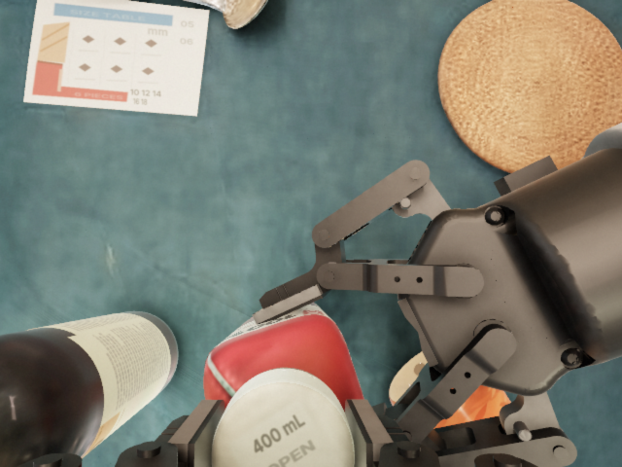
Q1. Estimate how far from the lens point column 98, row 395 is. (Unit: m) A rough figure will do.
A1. The z-distance from the camera to point column 98, row 395 is 0.16 m.

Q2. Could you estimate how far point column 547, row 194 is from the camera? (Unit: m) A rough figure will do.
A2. Point column 547, row 194 has a depth from the camera of 0.15 m.

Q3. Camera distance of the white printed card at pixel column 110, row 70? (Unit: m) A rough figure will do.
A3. In camera coordinates, the white printed card at pixel column 110, row 70 has a depth of 0.31 m.

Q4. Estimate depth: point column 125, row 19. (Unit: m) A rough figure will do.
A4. Measured from the camera, point column 125, row 19 is 0.32 m away.

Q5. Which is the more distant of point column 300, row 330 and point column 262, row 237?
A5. Between point column 300, row 330 and point column 262, row 237, the greater distance from the camera belongs to point column 262, row 237.

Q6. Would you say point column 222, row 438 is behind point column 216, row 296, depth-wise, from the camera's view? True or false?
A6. false

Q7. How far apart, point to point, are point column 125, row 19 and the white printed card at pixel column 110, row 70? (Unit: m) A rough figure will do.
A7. The 3D distance between point column 125, row 19 and the white printed card at pixel column 110, row 70 comes to 0.05 m.

